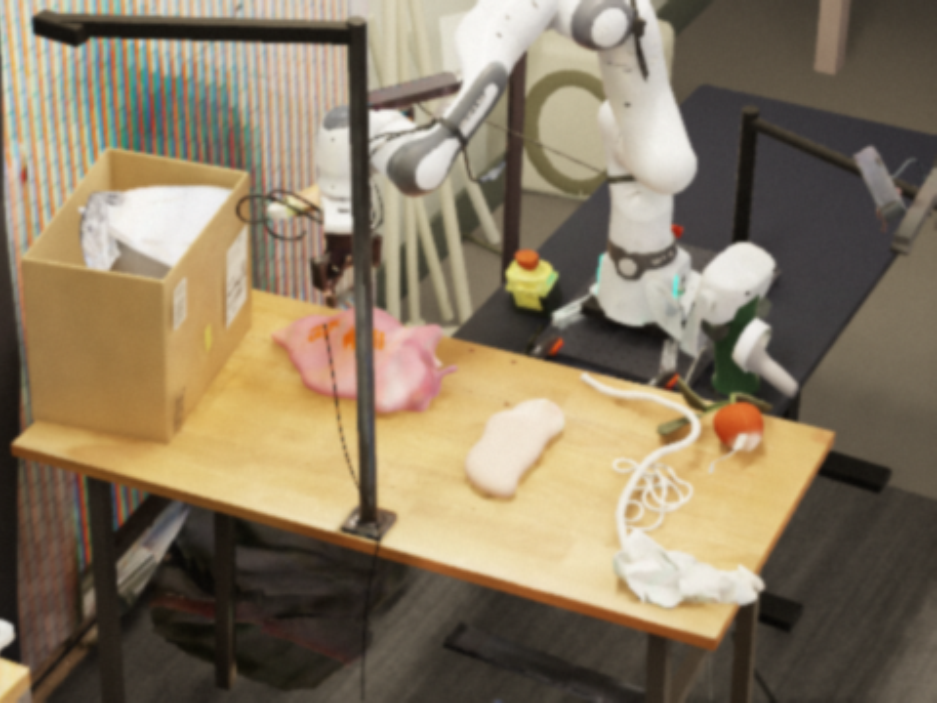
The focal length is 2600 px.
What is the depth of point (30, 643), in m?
5.006
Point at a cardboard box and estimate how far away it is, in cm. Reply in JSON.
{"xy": [147, 379], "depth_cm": 421.5}
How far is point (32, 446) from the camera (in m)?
4.278
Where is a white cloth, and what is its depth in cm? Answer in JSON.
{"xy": [652, 582], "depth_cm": 391.2}
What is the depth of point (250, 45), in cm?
523.4
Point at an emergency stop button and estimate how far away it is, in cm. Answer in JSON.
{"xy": [533, 278], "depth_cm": 477.7}
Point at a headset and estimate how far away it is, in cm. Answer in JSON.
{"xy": [727, 278], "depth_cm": 446.1}
